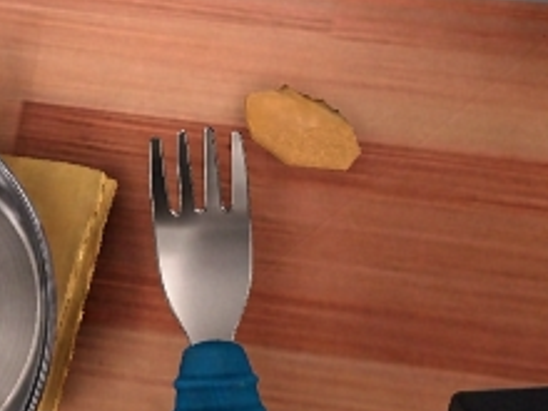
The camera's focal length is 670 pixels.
Check whether the distance from the camera to the spot at (88, 369) exceeds 30 centimeters.
a) No
b) Yes
a

What is the distance between the camera and the spot at (183, 178)?
a) 50.5 centimeters
b) 16.6 centimeters
c) 28.9 centimeters
b

Could you estimate how far the spot at (514, 230) is from the camera?
a) 12.4 centimeters
b) 20.0 centimeters
c) 7.7 centimeters
b

9 centimeters — is the spot at (514, 354) closer than that to the camera?
a) No
b) Yes
a

The spot at (514, 354) from the spot at (472, 75), distance?
a) 4.0 centimeters
b) 7.9 centimeters
b

